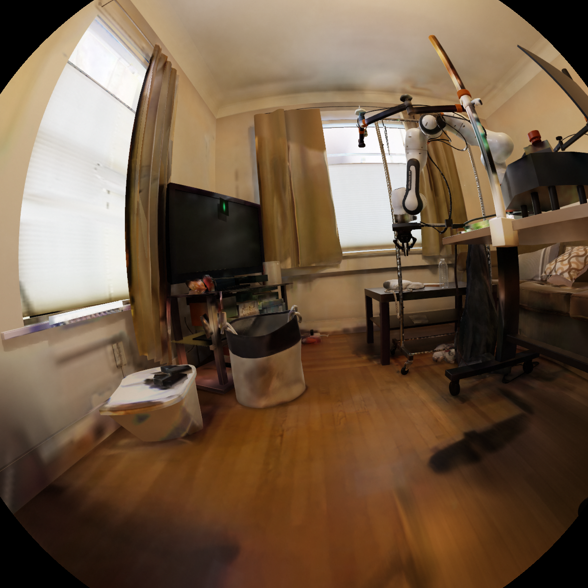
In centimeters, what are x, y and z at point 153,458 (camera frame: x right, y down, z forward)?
(-52.0, 60.5, 66.4)

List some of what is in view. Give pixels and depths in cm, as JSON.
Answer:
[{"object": "fabric laundry basket", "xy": [254, 346], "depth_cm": 101.8}, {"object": "patterned pillow", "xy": [571, 266], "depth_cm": 82.5}, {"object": "clothes rack", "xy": [410, 361], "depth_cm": 123.7}]

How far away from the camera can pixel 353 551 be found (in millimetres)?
322

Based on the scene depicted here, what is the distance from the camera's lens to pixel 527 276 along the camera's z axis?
1.425m

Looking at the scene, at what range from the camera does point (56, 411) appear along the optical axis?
528mm

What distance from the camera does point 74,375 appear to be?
0.669m

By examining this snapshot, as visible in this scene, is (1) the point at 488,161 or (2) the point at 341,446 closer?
(1) the point at 488,161

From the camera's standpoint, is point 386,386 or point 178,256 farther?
point 178,256

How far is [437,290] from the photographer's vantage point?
4.491ft

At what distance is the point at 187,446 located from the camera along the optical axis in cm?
76.3

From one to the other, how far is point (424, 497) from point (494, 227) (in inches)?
30.03

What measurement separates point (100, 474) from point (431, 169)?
123.91 inches

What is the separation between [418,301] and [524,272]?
1130 millimetres

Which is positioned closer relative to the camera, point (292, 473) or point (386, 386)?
point (292, 473)

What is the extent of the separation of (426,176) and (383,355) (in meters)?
1.751

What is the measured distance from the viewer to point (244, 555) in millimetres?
325

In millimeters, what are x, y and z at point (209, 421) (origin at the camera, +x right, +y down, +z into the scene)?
(-381, 570, 960)

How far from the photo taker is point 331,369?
149.0 cm
